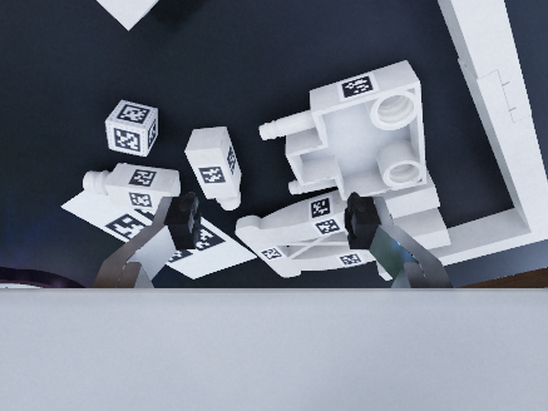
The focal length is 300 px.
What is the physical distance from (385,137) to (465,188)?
0.12m

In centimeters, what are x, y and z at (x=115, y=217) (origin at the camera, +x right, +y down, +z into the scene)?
(-19.0, 1.1, 36.6)

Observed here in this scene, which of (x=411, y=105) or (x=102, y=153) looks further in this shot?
(x=102, y=153)

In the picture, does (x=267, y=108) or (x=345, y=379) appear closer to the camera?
(x=345, y=379)

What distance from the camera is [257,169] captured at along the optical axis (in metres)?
0.29

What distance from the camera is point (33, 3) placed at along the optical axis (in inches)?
7.17

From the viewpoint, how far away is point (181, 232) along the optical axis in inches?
4.89

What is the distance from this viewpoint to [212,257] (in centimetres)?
43.0

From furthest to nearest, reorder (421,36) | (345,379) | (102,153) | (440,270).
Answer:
(102,153)
(421,36)
(440,270)
(345,379)

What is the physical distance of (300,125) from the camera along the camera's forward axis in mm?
223

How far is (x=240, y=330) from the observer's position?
8.6 centimetres

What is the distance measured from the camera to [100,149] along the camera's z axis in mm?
282

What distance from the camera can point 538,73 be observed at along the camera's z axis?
20.6 centimetres

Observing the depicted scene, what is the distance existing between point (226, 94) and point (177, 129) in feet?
0.20

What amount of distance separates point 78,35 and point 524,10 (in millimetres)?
294

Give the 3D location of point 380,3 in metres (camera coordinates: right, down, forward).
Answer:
(0.066, -0.127, 0.174)
